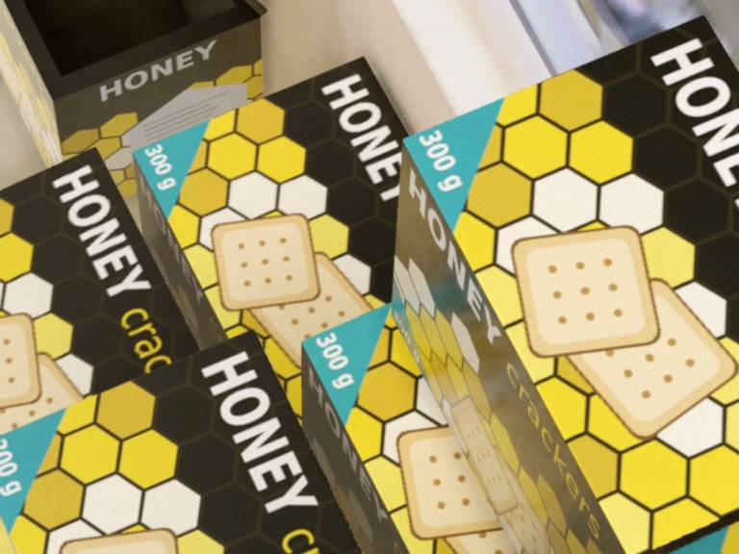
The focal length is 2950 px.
the spot at pixel (676,89) distance from lens (cm) = 86.4
which nearer the spot at pixel (224,415) vs the spot at pixel (115,374) = spot at pixel (224,415)
the spot at pixel (541,269) camera distance (cm) = 83.9
the spot at pixel (676,331) observed depth (cm) = 83.1
distance from camera to the spot at pixel (594,174) (cm) = 85.2
measured distance the spot at pixel (594,174) to the spot at pixel (676,89) (cm) = 3.8
